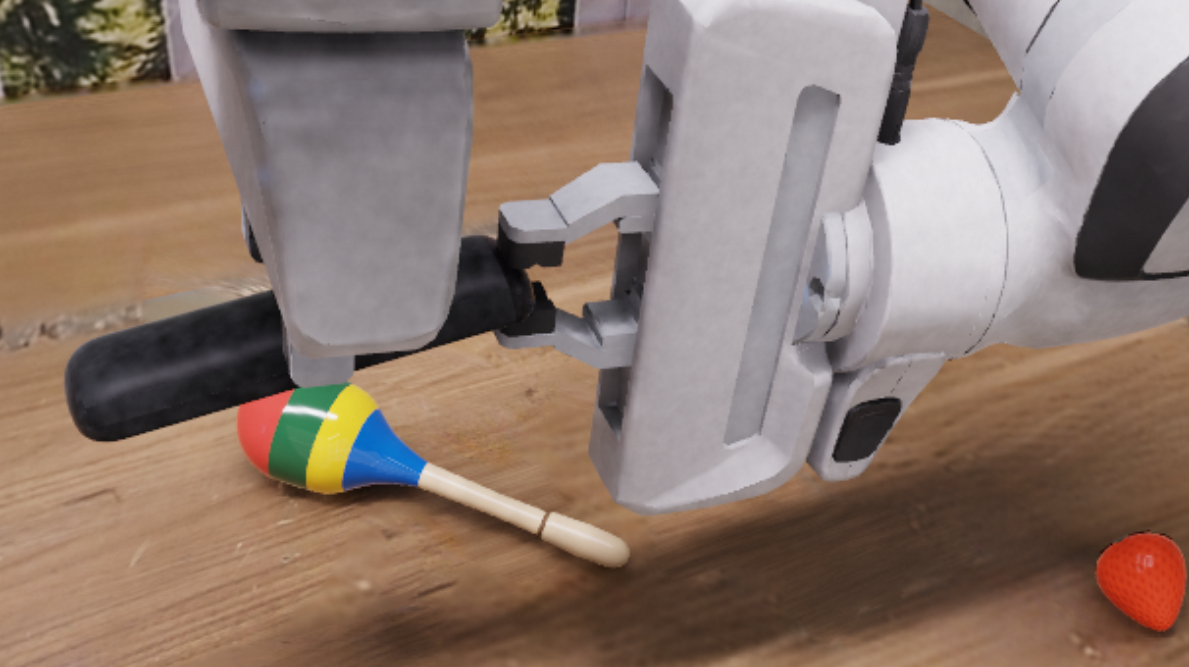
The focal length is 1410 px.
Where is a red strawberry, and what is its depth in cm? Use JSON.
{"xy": [1133, 562], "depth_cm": 67.4}
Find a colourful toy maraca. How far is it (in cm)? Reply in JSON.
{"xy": [316, 420], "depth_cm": 63.4}
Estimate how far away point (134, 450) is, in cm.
67.2
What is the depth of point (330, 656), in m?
0.592
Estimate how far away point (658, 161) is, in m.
0.460
